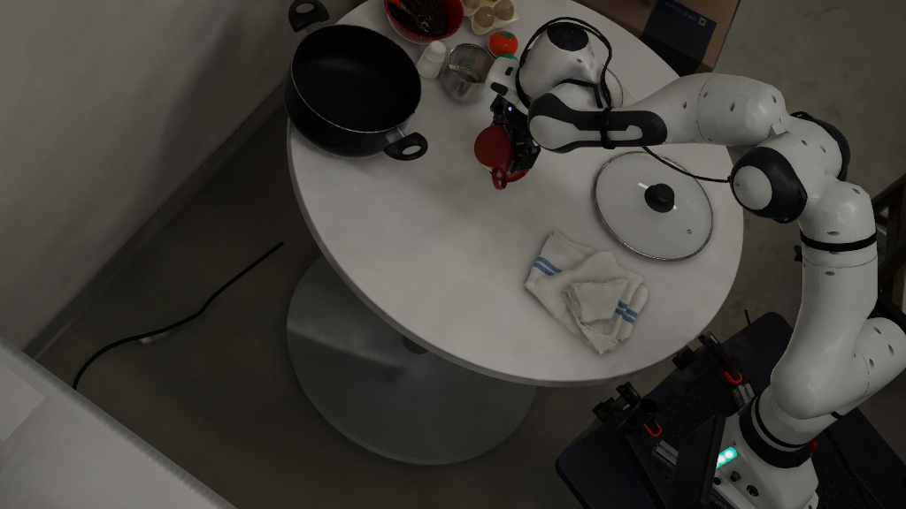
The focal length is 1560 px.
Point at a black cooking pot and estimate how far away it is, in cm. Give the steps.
Location: (361, 115)
Edge pixels: (285, 76), (421, 83)
Size in pixels = √((421 - 285)² + (83 - 76)²) = 136 px
Real size ≈ 25.3 cm
Depth = focal length · real size / size in pixels = 1560 · 25.3 / 136 = 290.2 cm
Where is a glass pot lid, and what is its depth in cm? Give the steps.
Location: (654, 216)
Edge pixels: (595, 177), (709, 239)
Size in pixels = √((709 - 595)² + (239 - 177)²) = 130 px
Real size ≈ 24.9 cm
Depth = focal length · real size / size in pixels = 1560 · 24.9 / 130 = 298.8 cm
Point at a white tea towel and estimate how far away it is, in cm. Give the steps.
Location: (582, 299)
Edge pixels: (541, 251), (632, 325)
Size in pixels = √((632 - 541)² + (325 - 251)²) = 117 px
Real size ≈ 21.4 cm
Depth = focal length · real size / size in pixels = 1560 · 21.4 / 117 = 285.3 cm
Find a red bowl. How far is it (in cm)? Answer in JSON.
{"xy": [451, 10], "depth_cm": 306.7}
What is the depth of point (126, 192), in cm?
312.3
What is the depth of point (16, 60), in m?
2.194
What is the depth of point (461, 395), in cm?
351.9
